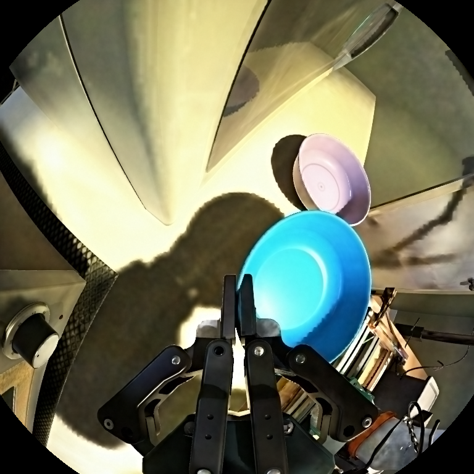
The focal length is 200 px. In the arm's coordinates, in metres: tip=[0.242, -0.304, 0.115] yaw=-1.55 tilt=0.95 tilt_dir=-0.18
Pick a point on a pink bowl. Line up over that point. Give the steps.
Pink bowl: at (324, 186)
Spot straight below the gripper: (217, 276)
Error right in the image ≈ 0.136 m
Error up in the image ≈ 0.109 m
Image right, in the arm's axes = (cos(yaw), sin(yaw)) = (cos(-1.55), sin(-1.55)) = (0.021, -1.000)
Image up, in the arm's axes = (-sin(yaw), cos(yaw)) = (1.000, 0.021)
Move = error right × image right + error up × image up = 0.136 × (0.021, -1.000) + 0.109 × (1.000, 0.021) = (0.112, -0.134) m
New position = tip + move = (0.242, -0.304) + (0.112, -0.134) = (0.354, -0.438) m
Length of the move = √(0.112² + (-0.134)²) = 0.175 m
Already lined up (within 0.02 m)? 0.175 ≥ 0.02, so no
